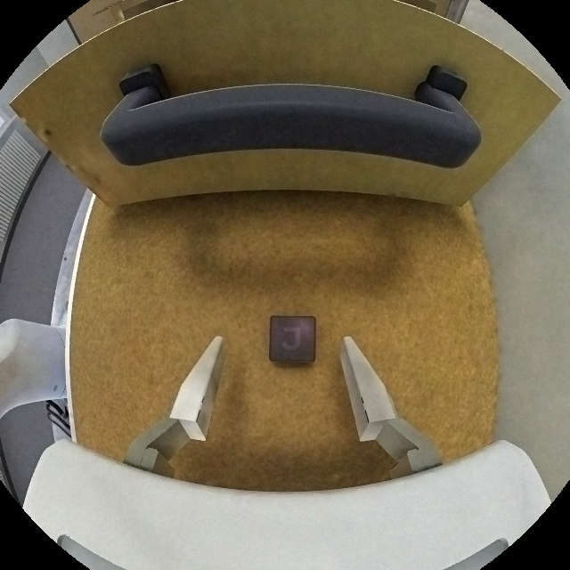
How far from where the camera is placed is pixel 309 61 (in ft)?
0.289

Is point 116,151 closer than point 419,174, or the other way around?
point 116,151

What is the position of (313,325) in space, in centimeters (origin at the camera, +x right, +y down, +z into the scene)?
(2.0, 2.7, 15.9)

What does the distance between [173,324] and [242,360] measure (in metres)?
0.070

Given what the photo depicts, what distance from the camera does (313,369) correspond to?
18.2 centimetres

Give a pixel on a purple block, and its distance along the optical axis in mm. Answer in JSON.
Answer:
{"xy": [300, 329], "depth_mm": 158}

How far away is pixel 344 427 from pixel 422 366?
87mm

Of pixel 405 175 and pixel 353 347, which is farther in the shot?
pixel 405 175

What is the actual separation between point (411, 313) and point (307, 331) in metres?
0.104

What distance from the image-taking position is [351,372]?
11.5 cm

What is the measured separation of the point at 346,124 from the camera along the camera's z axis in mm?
73

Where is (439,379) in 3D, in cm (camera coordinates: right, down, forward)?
(14.2, 8.7, 17.5)

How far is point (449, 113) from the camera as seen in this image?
0.070 meters

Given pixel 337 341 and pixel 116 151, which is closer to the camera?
pixel 116 151

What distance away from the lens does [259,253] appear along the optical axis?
0.207 metres

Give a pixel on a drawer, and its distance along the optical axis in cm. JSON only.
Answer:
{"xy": [242, 101], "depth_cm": 6.8}

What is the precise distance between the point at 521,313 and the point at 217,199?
0.330 meters

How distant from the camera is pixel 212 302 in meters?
0.197

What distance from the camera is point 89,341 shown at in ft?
0.612
